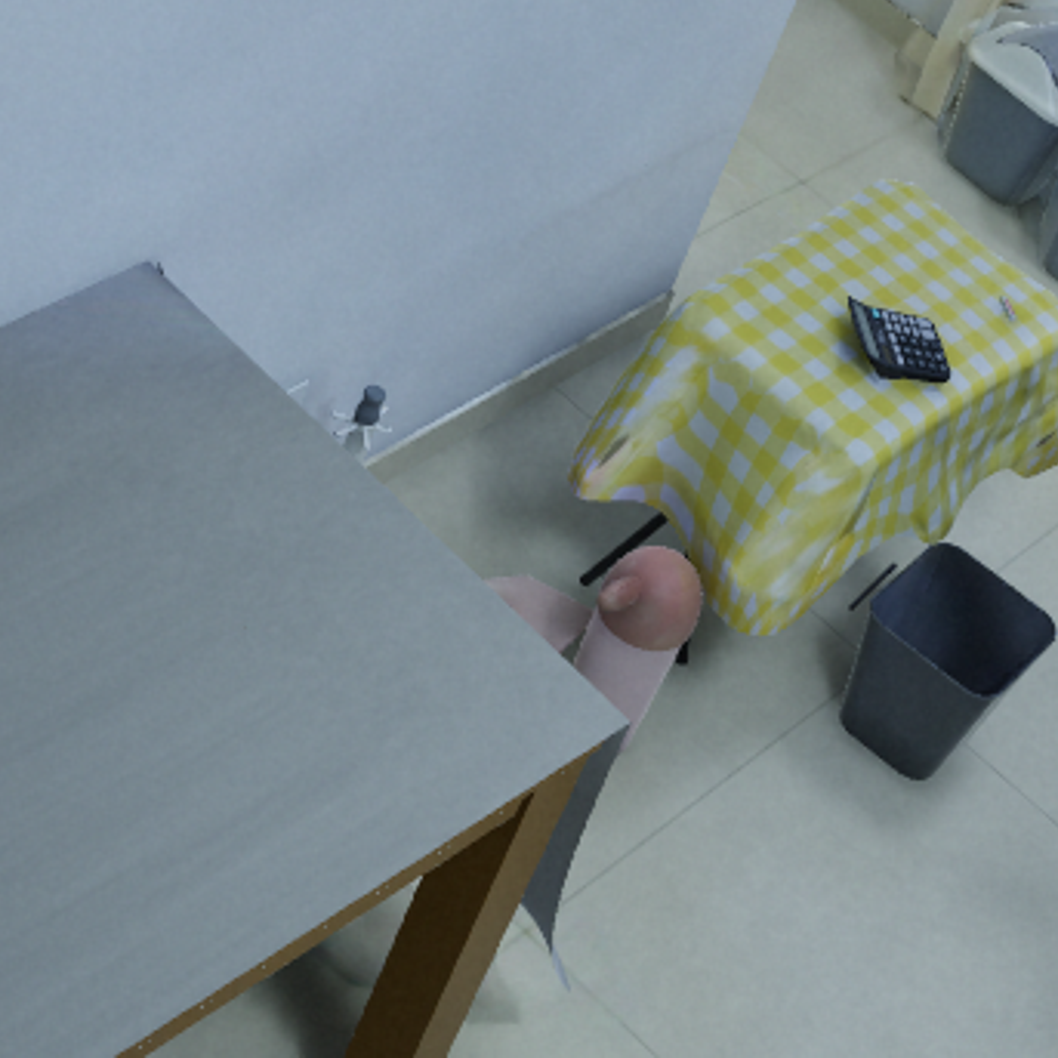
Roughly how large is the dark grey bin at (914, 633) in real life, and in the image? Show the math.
True size ≈ 31.3 cm
Opposite edges: (860, 740), (999, 576)
Size in the image = sqrt((999 - 860)^2 + (740 - 576)^2) = 215 px
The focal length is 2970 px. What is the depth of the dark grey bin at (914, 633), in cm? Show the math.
Distance from the camera = focal length * true size / size in the image = 2970 * 31.3 / 215 = 432.4 cm
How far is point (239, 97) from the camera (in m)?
3.378
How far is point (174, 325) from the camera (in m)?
3.386
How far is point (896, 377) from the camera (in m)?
4.015
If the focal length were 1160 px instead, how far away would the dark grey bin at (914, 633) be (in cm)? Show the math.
Distance from the camera = focal length * true size / size in the image = 1160 * 31.3 / 215 = 168.9 cm
